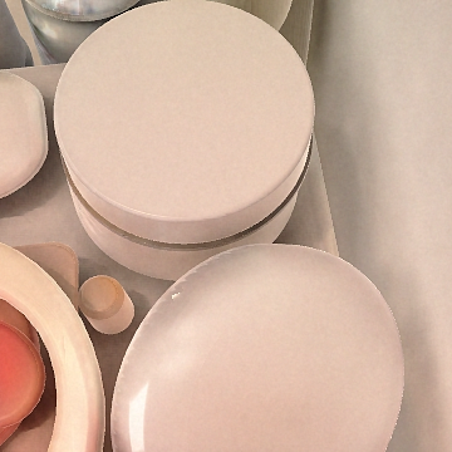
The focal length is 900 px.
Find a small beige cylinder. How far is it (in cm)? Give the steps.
Pixel: (107, 294)
Edges: (87, 318), (124, 291)
Apparent size = sqrt((124 - 87)^2 + (318 - 291)^2) = 46 px
Actual size ≈ 1.1 cm
Depth = focal length * actual size / apparent size = 900 * 1.1 / 46 = 21.5 cm
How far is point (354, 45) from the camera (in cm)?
25.0
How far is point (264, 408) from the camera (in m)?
0.196
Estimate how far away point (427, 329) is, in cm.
20.9
